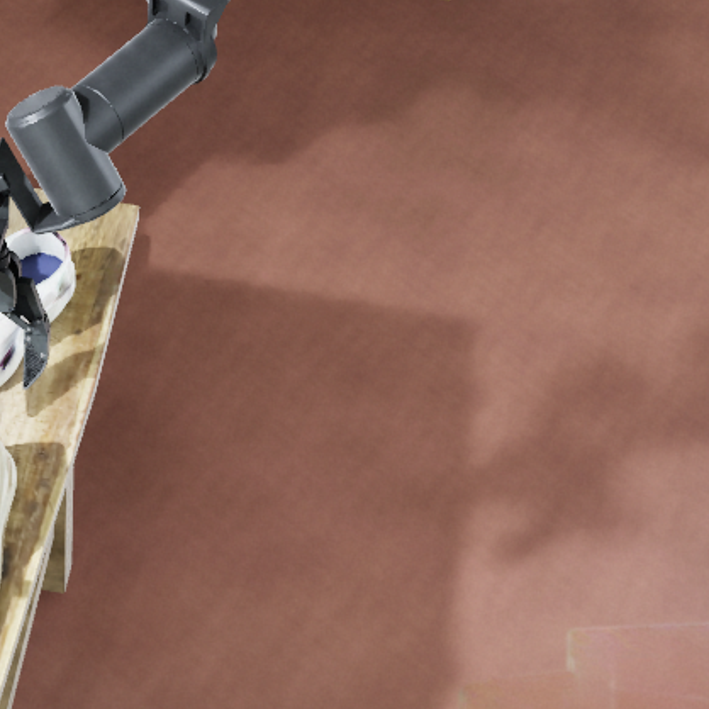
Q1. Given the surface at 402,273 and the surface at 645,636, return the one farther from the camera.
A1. surface at 402,273

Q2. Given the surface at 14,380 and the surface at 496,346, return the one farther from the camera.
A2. surface at 496,346

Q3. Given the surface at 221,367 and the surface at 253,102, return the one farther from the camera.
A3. surface at 253,102

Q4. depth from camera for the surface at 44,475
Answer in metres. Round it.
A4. 1.8

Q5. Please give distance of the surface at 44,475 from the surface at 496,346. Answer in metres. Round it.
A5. 1.5

